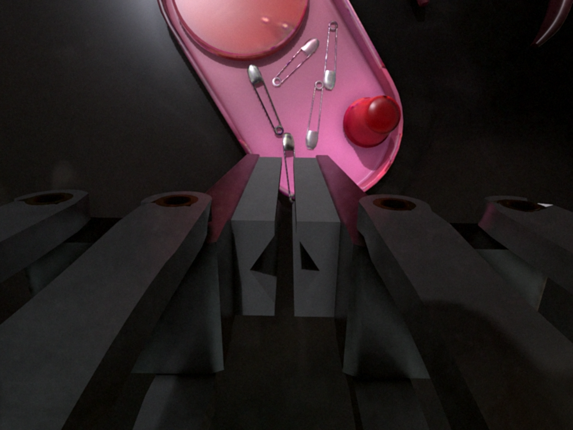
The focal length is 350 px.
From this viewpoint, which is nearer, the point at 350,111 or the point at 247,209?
the point at 247,209

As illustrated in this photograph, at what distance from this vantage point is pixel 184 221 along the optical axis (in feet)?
0.140

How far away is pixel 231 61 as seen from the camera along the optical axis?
0.142m

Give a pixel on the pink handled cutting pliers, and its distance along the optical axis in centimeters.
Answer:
(551,19), 14.8 centimeters

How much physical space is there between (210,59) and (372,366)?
0.129 meters

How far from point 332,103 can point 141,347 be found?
0.136 m

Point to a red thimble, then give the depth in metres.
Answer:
(369,115), 0.129 metres

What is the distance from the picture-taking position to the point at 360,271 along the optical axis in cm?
4.9

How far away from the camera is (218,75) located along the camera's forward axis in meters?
0.142

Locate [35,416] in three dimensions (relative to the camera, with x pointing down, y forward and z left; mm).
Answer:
(10, 17, 12)

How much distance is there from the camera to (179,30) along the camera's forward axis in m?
0.139

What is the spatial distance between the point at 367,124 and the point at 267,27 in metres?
0.055

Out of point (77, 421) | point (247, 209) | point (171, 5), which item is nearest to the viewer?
point (77, 421)

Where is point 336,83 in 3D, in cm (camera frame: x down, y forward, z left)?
(-5.4, 14.7, -2.1)

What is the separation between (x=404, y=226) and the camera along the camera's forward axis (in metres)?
0.042

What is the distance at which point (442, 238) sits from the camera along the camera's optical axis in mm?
39

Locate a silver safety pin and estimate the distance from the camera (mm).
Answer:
(256, 79), 141 mm

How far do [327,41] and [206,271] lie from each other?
0.126 meters

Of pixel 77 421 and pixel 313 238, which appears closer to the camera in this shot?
pixel 77 421

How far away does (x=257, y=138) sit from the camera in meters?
0.145
